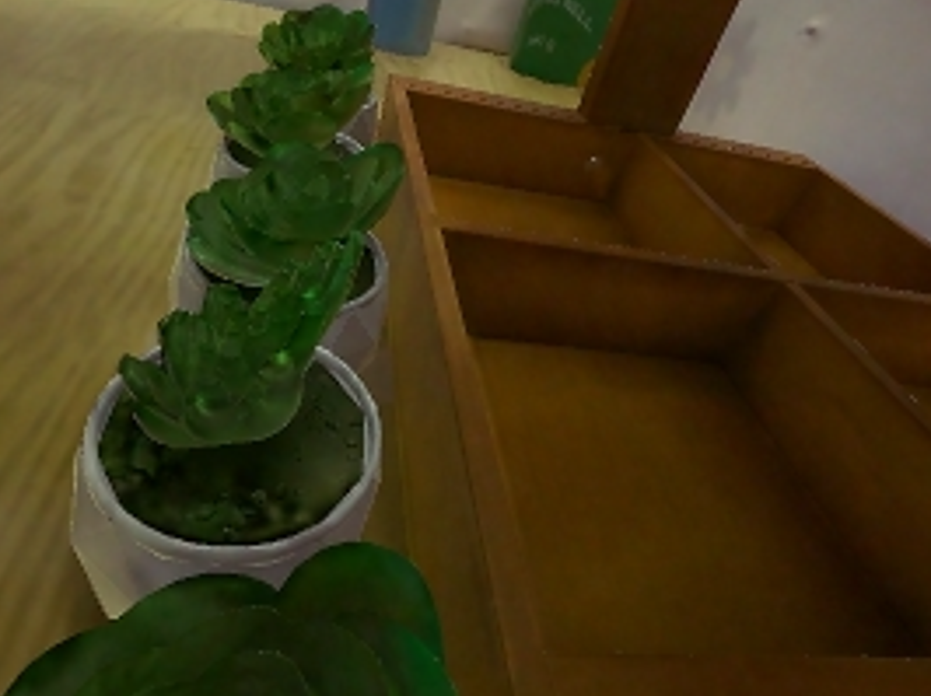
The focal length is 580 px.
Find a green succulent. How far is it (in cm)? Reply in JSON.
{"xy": [222, 456], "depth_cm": 11.2}
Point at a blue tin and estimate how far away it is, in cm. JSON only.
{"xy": [407, 19], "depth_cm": 49.2}
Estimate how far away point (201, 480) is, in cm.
10.6
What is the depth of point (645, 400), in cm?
20.9
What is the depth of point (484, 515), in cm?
10.5
